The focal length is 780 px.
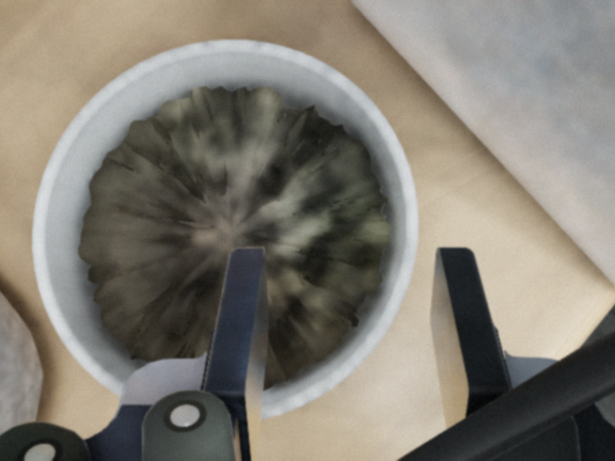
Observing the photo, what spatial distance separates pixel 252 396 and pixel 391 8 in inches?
4.81

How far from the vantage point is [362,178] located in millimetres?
184

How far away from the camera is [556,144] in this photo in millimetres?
181

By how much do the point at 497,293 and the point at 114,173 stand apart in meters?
0.11

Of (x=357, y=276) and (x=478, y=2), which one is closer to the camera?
(x=478, y=2)

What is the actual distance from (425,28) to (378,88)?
0.114ft

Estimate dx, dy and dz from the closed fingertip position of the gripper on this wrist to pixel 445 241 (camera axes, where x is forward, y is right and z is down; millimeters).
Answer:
(73, 31, -7)

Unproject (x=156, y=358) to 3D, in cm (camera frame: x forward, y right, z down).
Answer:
(18.2, -3.5, 3.0)

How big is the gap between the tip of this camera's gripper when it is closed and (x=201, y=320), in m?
0.05

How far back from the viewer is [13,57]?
0.23m

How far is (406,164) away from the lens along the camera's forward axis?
16.8 centimetres

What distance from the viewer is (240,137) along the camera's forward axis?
185 millimetres

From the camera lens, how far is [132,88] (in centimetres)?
17.5

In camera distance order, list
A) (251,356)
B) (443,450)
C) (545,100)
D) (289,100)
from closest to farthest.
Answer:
1. (443,450)
2. (251,356)
3. (545,100)
4. (289,100)

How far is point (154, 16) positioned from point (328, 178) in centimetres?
8.6

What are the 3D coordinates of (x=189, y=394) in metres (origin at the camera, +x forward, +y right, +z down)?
(0.110, -0.017, 0.023)

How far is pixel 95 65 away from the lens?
0.759 ft

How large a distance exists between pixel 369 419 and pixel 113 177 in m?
0.10

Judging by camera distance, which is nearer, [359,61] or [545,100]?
[545,100]

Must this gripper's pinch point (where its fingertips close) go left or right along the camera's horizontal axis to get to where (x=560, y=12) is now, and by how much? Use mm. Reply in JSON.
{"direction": "right", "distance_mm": 36}

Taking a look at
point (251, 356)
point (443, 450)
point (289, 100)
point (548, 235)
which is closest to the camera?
point (443, 450)

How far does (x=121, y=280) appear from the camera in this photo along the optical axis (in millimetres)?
183

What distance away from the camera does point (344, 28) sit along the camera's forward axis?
9.09 inches

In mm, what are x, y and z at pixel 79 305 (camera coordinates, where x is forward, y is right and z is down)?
(178, -52, 17)

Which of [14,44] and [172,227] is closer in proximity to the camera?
[172,227]

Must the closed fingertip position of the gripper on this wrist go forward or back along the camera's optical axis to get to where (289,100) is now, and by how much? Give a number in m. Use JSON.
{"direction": "forward", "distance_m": 0.045}

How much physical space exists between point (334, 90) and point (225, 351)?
0.248 feet
